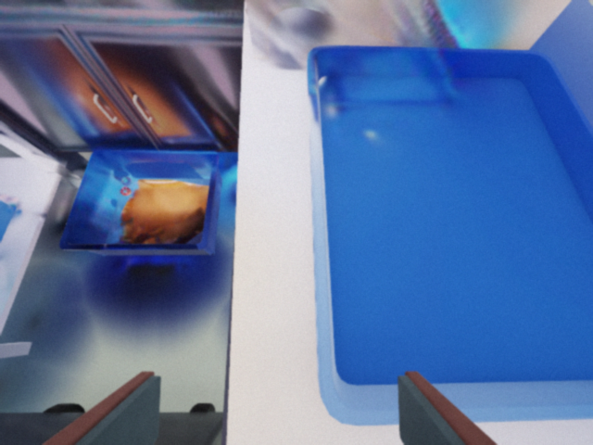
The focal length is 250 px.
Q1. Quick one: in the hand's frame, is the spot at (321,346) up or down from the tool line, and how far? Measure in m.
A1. Down by 0.017 metres.

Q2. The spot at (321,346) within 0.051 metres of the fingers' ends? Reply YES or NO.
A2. NO.

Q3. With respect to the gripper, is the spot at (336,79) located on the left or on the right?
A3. Right.

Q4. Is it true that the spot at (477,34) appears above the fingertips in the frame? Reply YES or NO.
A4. YES.

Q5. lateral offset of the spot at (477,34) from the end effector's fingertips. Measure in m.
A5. Right by 0.228 metres.

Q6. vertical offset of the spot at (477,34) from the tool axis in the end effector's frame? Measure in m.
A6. Up by 0.310 metres.

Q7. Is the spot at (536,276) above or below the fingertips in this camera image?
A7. Above.

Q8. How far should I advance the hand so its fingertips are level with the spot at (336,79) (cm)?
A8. 19.3 centimetres.

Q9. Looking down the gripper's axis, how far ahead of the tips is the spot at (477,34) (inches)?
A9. 7.2 inches.

